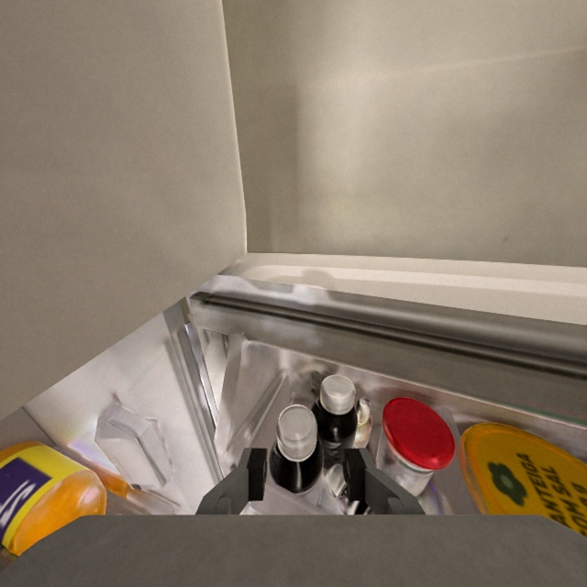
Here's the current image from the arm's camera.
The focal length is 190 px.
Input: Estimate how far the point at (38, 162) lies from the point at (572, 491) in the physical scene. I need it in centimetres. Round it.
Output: 31
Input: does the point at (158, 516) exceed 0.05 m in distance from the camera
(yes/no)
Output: Yes
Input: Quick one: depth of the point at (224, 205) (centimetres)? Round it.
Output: 11
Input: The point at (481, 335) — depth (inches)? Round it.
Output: 4
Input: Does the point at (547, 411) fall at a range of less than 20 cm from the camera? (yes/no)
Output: Yes
